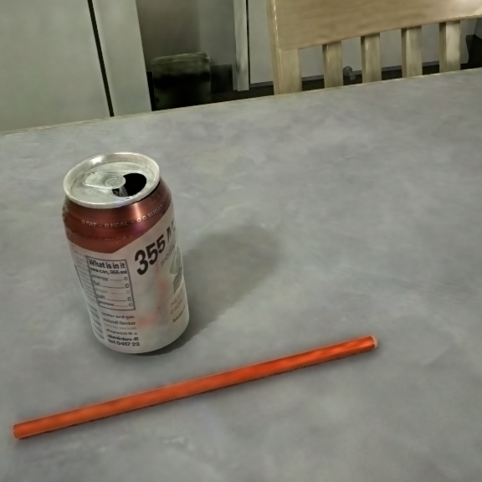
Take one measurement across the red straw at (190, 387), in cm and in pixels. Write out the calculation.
True size ~ 22.9 cm
Endpoints: (13, 432), (377, 341)
Apparent size = sqrt((377 - 13)**2 + (432 - 341)**2) = 375 px
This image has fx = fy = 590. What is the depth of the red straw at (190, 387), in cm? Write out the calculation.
Depth = focal length * true size / apparent size = 590 * 22.9 / 375 = 36.0 cm
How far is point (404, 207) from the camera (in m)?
0.508
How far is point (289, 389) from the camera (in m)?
0.364
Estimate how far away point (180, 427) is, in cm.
34.7
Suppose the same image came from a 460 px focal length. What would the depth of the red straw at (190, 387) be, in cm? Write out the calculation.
Depth = focal length * true size / apparent size = 460 * 22.9 / 375 = 28.1 cm
